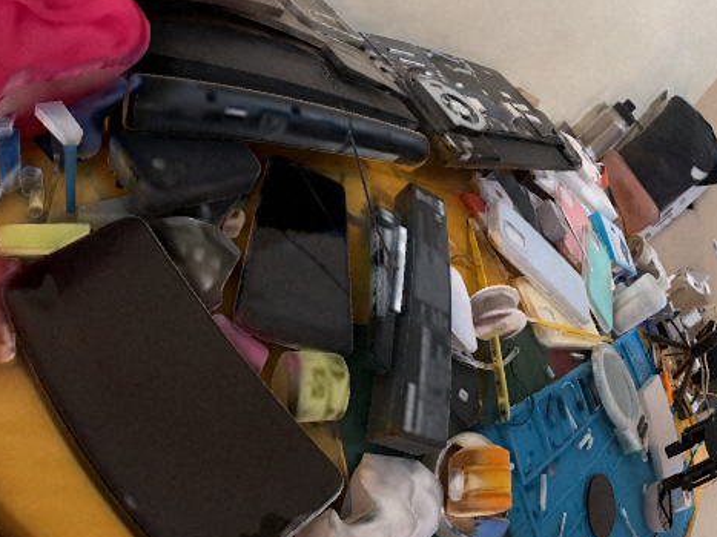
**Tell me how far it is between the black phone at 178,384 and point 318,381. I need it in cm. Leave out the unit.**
6.1

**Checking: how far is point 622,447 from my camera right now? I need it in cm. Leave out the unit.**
32.5

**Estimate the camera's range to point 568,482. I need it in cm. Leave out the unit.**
25.3

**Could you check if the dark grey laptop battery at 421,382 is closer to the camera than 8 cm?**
nope

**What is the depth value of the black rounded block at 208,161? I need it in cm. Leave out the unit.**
18.4

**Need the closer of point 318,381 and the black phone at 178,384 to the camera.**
black phone at 178,384

